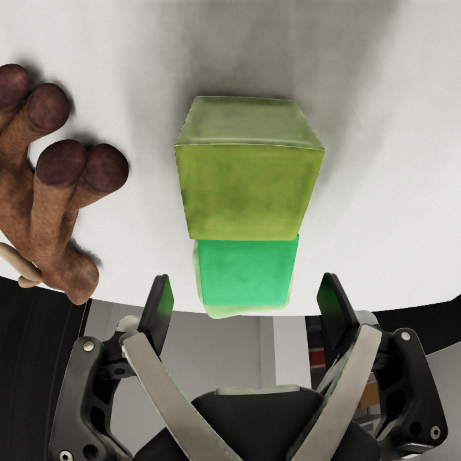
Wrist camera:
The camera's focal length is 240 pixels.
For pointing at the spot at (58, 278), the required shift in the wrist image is down.
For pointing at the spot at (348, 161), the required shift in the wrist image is up.
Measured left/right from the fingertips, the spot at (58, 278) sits 0.18 metres left.
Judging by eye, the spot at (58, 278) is 0.19 metres from the camera.
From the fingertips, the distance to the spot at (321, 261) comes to 0.13 metres.
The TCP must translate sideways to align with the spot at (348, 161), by 0.07 metres right.
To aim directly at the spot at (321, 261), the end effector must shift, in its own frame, down.
